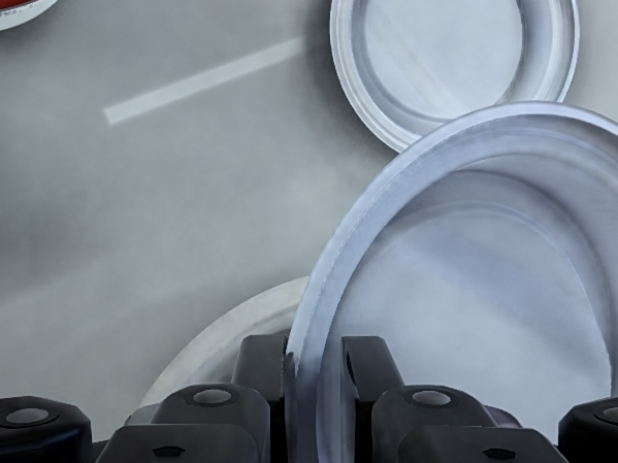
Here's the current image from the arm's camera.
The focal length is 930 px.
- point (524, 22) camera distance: 13.6 in
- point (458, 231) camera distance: 6.3 in
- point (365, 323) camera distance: 5.9 in
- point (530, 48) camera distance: 13.6 in
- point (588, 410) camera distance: 3.7 in
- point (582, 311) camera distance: 6.9 in
